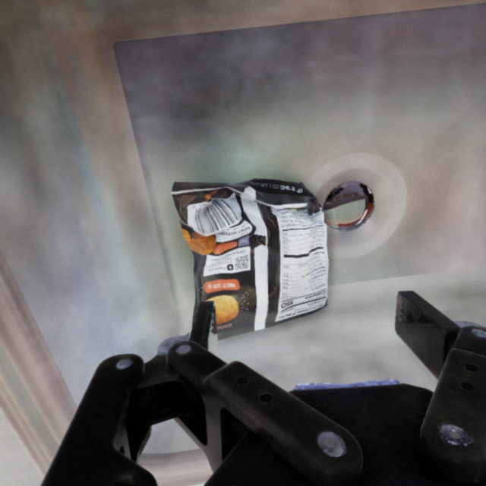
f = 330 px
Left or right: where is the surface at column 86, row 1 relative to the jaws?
Left, no doubt.
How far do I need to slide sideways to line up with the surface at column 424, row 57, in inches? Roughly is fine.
4 inches right, roughly.
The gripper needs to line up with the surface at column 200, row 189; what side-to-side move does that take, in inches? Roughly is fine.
Probably 2 inches left.
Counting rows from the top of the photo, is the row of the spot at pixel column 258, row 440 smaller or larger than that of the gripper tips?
The row number is larger for the spot at pixel column 258, row 440.
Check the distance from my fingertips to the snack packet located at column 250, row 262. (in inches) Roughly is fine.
Approximately 3 inches.
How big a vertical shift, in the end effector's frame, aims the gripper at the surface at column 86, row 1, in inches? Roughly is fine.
Move 6 inches up.
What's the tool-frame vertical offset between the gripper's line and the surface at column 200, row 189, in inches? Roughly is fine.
You need 2 inches up.
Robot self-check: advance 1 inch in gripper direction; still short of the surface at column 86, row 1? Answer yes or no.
yes
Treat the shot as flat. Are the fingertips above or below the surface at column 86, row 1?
The fingertips appear below the surface at column 86, row 1 in the shot.
